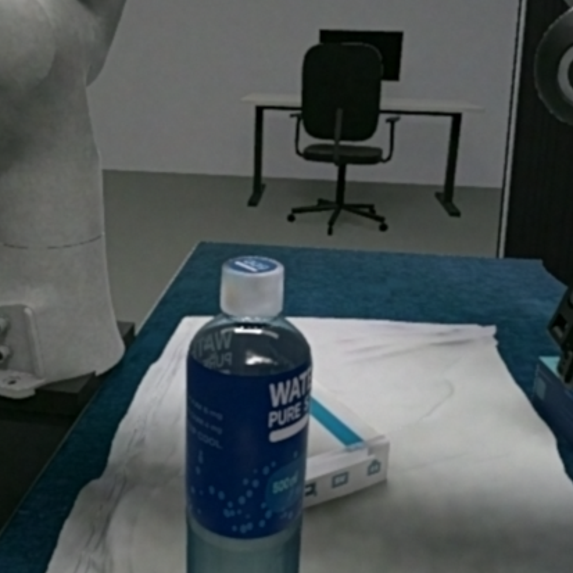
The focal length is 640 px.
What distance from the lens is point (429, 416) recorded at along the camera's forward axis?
2.097 feet

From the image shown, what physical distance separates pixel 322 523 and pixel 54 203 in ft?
1.213

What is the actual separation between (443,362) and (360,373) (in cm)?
11.1

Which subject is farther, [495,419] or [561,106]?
[495,419]

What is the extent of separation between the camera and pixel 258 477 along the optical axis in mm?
315

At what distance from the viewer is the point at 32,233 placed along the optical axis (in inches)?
23.62

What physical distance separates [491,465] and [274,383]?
1.140 ft

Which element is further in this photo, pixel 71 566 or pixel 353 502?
pixel 353 502

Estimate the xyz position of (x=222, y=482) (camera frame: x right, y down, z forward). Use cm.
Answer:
(-3.2, 9.4, 31.6)

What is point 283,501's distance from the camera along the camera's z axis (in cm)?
32.7

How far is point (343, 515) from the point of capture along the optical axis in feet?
1.646

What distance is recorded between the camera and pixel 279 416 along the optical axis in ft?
1.008

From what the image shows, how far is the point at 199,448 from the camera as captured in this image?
1.046ft

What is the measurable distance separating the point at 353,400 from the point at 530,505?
193mm

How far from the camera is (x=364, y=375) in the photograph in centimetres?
71.7

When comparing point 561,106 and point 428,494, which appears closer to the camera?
point 561,106

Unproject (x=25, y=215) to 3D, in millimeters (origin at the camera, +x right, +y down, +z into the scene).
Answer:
(-249, -67, 593)
